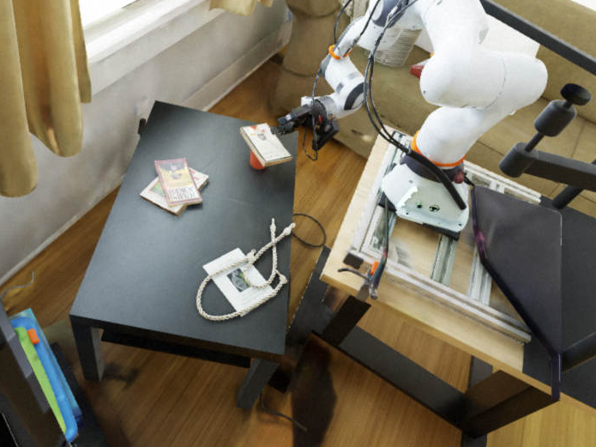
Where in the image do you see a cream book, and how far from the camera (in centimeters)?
(270, 153), 148.8 centimeters

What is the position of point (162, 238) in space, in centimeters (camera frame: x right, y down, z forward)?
(-39.2, 4.5, 128.8)

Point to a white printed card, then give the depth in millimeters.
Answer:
(237,290), 1250 millimeters

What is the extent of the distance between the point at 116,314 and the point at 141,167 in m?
0.524

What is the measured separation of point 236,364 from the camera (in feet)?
4.464

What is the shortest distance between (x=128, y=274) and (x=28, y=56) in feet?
1.908

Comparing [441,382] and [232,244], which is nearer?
[232,244]

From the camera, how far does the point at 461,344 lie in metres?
1.027

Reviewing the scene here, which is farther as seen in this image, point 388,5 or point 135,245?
point 135,245

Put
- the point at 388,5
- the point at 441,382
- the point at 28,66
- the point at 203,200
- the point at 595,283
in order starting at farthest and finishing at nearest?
1. the point at 441,382
2. the point at 203,200
3. the point at 595,283
4. the point at 388,5
5. the point at 28,66

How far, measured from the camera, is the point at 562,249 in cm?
127.8

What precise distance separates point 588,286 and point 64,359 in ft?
4.768

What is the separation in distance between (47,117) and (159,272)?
48.7 centimetres

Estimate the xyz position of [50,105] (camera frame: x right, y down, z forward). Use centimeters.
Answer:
(-52.7, -25.2, 92.1)

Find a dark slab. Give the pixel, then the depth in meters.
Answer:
(526, 276), 1.100 meters

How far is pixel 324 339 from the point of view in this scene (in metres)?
1.648

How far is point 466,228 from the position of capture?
4.063 ft

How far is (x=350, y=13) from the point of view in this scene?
2.049 metres

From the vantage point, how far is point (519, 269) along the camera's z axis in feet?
3.631

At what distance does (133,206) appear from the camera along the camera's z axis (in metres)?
1.331
